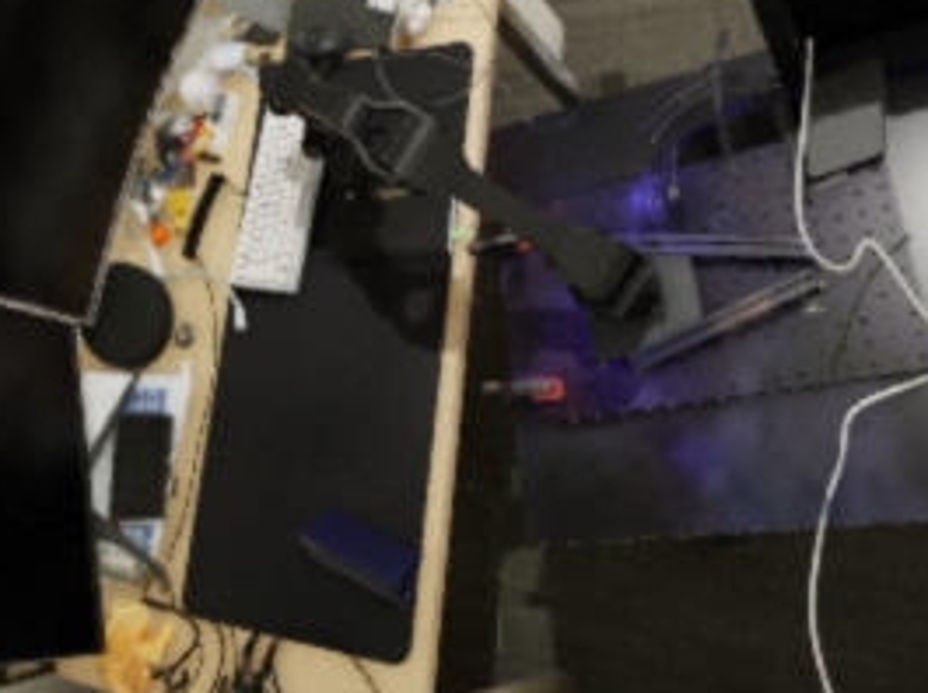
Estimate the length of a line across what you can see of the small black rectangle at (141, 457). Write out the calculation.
True size: about 16.7 cm
Opposite edges: (136, 520), (145, 413)
Apparent size = sqrt((145 - 136)^2 + (520 - 413)^2) = 107 px
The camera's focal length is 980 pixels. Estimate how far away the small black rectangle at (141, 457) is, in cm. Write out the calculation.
Depth = focal length * true size / apparent size = 980 * 16.7 / 107 = 153.0 cm
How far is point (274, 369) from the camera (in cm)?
152.4
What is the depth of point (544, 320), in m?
1.33
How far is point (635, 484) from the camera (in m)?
1.22
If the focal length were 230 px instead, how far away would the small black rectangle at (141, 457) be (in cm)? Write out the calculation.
Depth = focal length * true size / apparent size = 230 * 16.7 / 107 = 35.9 cm
